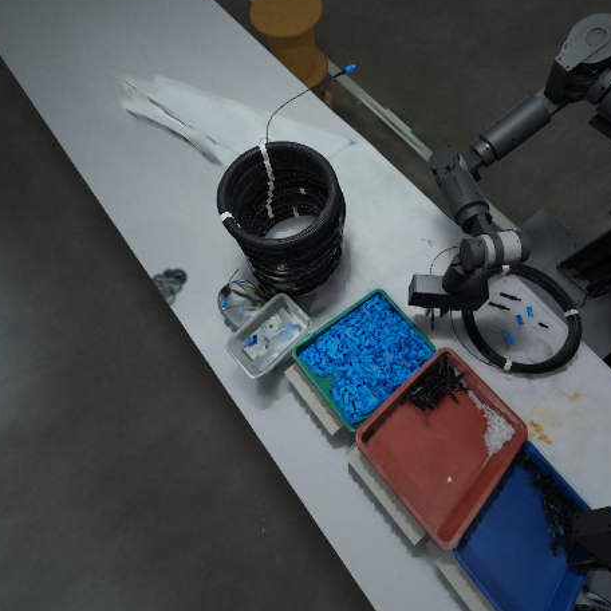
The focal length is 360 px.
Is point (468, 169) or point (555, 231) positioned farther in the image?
point (555, 231)

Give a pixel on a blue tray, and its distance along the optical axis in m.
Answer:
[511, 559], 0.734 m

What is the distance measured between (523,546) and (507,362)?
37.7cm

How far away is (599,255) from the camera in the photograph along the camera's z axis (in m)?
1.131

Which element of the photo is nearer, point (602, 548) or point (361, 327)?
point (602, 548)

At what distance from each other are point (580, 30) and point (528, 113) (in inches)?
5.90

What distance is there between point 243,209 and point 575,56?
2.268ft

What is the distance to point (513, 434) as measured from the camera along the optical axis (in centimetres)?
83.5

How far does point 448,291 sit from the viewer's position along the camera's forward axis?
73.2 cm

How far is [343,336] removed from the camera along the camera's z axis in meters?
0.890

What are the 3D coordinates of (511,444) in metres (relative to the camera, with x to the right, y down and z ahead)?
(0.472, 0.314, 0.811)

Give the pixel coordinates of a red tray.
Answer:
(422, 441)

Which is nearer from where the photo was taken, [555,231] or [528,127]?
[528,127]

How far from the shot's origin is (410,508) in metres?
0.703

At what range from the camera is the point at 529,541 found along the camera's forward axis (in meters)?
0.756

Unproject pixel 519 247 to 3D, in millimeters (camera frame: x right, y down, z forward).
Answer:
(364, -100, 577)

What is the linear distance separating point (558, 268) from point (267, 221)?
1.096m

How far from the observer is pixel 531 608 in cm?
70.2

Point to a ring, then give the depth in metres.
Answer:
(225, 215), 0.715 metres

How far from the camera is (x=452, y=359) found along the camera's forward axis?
0.894 m
